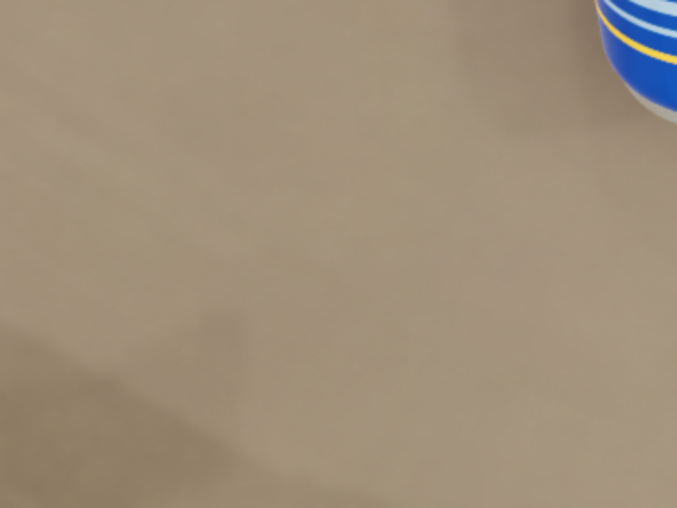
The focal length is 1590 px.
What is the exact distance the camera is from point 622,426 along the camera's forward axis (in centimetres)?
37.2

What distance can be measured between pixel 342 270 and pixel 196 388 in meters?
0.054

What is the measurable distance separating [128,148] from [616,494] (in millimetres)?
148

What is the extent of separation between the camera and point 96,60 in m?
0.321

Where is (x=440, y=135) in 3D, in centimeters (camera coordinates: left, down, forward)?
(-2.1, -2.4, 32.2)

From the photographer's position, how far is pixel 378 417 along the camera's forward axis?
14.94 inches

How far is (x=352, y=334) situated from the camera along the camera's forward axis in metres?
0.362

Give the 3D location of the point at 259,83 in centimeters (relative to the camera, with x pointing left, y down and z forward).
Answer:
(1.5, -3.4, 32.0)

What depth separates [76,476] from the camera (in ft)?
1.334

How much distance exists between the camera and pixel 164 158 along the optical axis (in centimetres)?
33.5

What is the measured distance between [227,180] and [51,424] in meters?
0.093

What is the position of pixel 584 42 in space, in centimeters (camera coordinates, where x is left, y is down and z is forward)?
(-4.7, -4.1, 30.3)

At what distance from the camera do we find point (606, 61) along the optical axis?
0.305 metres

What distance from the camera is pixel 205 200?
341mm

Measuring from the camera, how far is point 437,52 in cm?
30.9

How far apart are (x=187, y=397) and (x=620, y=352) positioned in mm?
103
